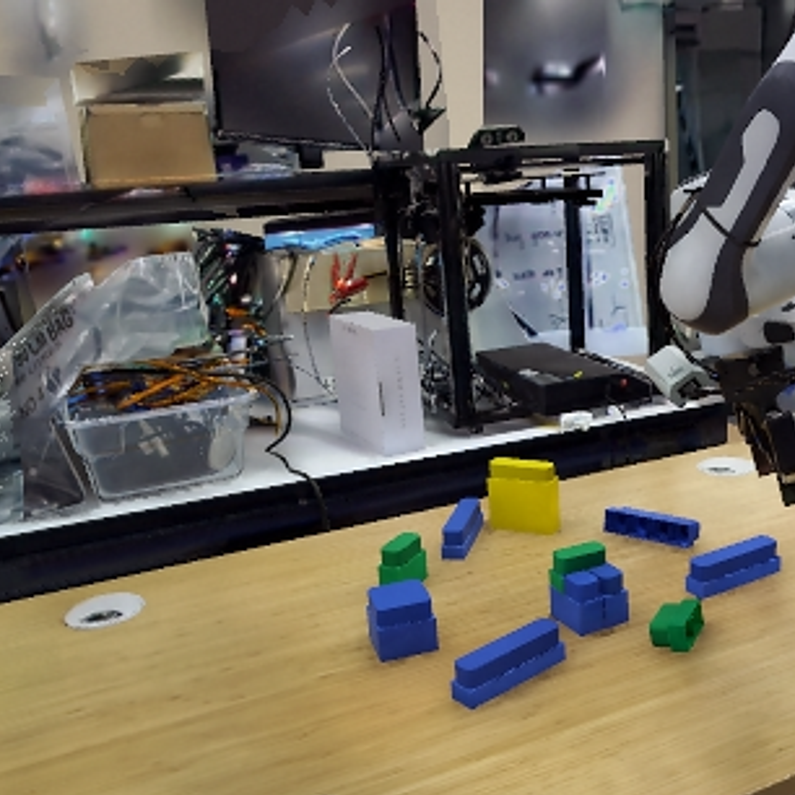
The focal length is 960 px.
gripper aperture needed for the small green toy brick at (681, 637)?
around 0.05 metres
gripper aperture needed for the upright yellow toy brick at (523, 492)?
around 0.10 metres
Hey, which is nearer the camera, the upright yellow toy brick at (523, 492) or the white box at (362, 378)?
the upright yellow toy brick
